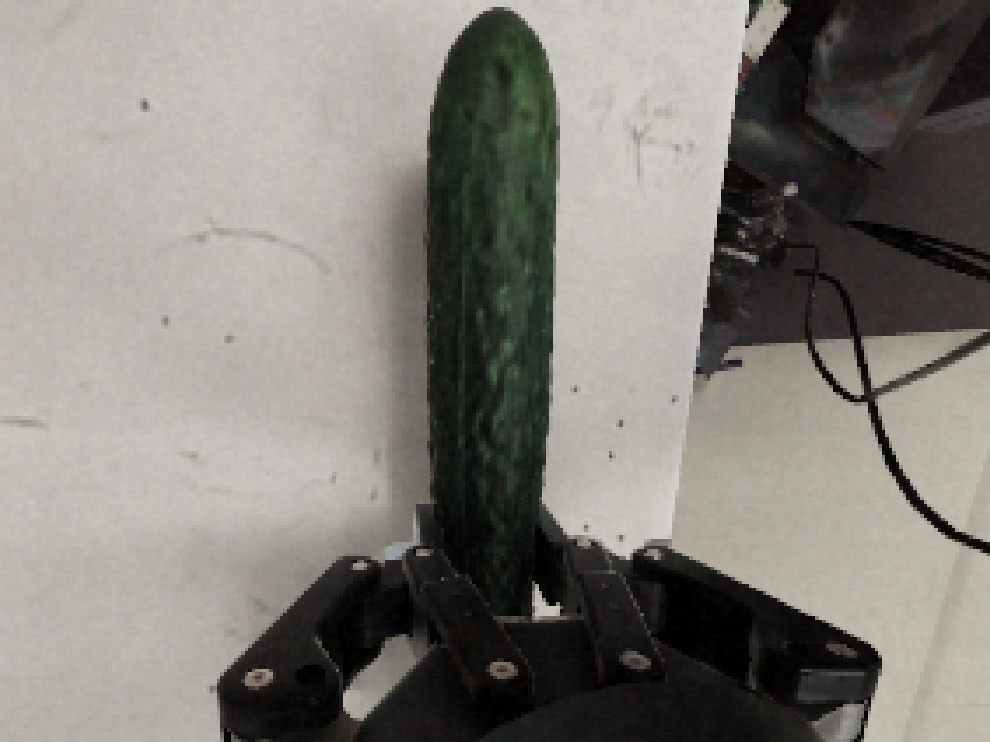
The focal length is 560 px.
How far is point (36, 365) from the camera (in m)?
0.229
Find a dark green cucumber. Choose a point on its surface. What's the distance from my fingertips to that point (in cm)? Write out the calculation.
Where the fingertips would meet: pixel (480, 530), depth ≈ 20.9 cm
Dark green cucumber: pixel (505, 113), depth ≈ 14.5 cm
Ahead = object depth - fingertip depth = 14.5 - 20.9 = -6.4 cm
Right of the fingertips ≈ 0.0 cm
Down from the fingertips ≈ -11.8 cm
Straight-line distance = √(ahead² + right² + down²) = √((-6.4)² + 0.0² + (-11.8)²) = 13.4 cm
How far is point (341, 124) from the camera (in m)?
0.212
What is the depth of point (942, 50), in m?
0.494
